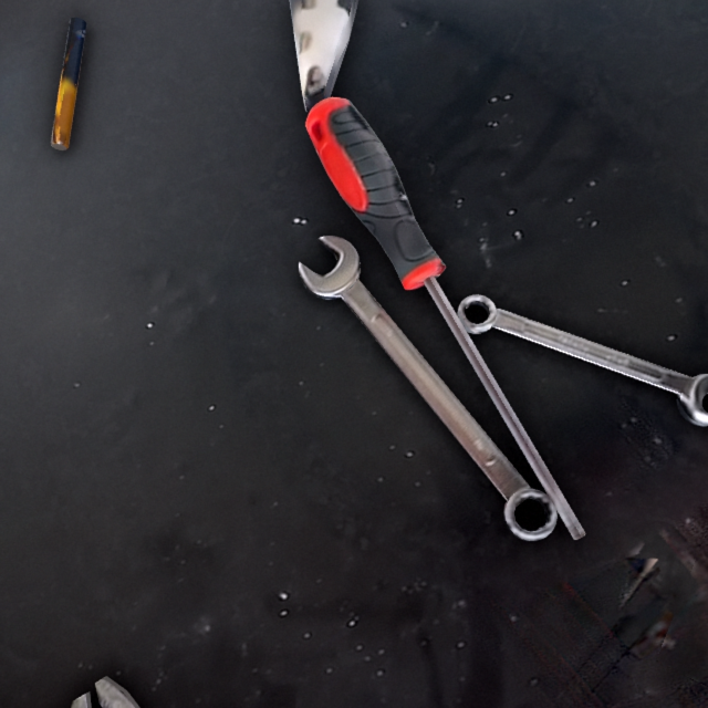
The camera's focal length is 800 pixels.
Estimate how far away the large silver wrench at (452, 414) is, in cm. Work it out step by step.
Physical span ≈ 17.2 cm
Endpoints: (332, 270), (551, 532)
Span in the image = √((551 - 332)² + (532 - 270)²) = 341 px
Distance from the camera = focal length × physical span / span in the image = 800 × 17.2 / 341 = 40.4 cm
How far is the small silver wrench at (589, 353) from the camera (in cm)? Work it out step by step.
Physical span ≈ 12.9 cm
Endpoints: (461, 301), (702, 400)
Span in the image = √((702 - 461)² + (400 - 301)²) = 261 px
Distance from the camera = focal length × physical span / span in the image = 800 × 12.9 / 261 = 39.5 cm
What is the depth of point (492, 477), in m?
0.39
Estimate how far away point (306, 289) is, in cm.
42.3
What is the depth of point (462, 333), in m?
0.40
